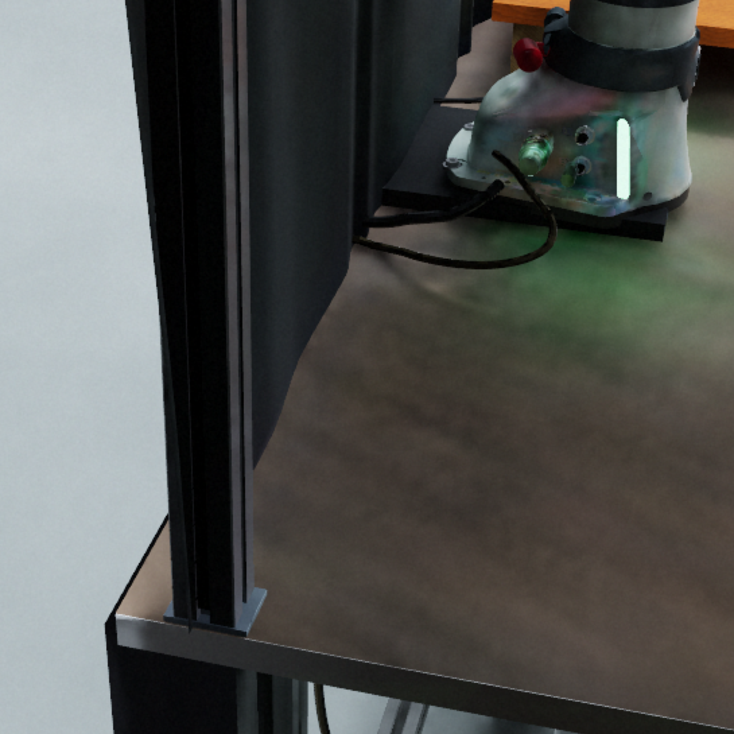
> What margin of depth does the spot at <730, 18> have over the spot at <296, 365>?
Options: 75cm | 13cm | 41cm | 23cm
41cm
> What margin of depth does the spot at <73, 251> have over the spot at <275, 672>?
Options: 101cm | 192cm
192cm
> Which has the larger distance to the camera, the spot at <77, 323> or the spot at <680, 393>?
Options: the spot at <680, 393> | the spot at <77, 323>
the spot at <77, 323>
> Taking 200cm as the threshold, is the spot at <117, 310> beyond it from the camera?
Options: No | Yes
Yes
